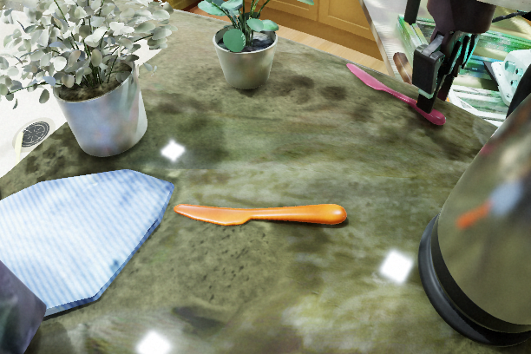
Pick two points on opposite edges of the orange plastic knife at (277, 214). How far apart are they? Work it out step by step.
Actual size ~ 16.4 cm
Endpoints: (181, 214), (347, 214)
Apparent size = 347 - 181 = 166 px
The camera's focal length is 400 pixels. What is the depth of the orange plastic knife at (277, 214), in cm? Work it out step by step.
Depth = focal length * actual size / apparent size = 400 * 16.4 / 166 = 39.5 cm
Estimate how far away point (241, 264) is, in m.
0.371
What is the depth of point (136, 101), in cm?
42.6
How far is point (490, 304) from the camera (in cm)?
27.3
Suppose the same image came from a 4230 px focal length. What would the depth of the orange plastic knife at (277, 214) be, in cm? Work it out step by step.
Depth = focal length * actual size / apparent size = 4230 * 16.4 / 166 = 417.9 cm
